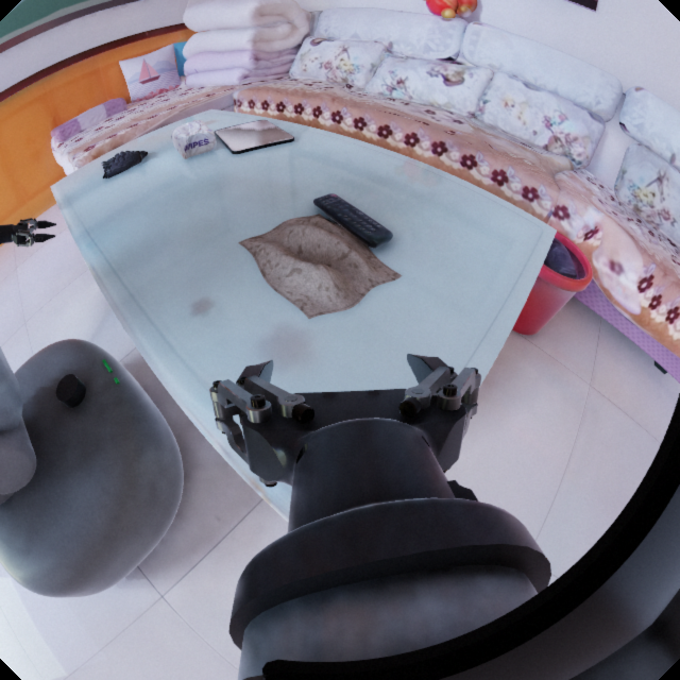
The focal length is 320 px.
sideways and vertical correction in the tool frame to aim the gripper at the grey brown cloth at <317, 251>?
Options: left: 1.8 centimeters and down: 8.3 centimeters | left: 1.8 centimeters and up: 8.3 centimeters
left: 1.8 centimeters and up: 8.3 centimeters
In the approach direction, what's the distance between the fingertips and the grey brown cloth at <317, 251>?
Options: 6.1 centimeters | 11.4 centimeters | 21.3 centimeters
21.3 centimeters
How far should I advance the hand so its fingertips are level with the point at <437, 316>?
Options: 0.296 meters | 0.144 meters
0.144 meters
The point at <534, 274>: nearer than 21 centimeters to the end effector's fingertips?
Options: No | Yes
No
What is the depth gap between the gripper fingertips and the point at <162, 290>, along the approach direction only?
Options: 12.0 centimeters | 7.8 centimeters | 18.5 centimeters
18.5 centimeters
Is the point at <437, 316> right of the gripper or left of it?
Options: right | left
right
